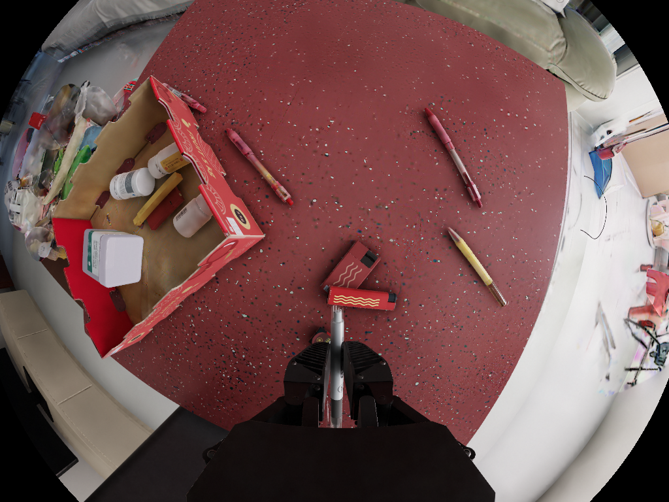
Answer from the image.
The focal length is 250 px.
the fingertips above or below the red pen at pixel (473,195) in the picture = below
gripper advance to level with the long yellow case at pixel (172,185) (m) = 0.099
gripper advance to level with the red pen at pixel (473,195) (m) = 0.092
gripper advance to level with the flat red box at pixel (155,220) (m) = 0.108
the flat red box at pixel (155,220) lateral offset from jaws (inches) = left by 9.9
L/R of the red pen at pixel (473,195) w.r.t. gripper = right
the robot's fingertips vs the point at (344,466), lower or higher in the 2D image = higher
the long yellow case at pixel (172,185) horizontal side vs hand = left
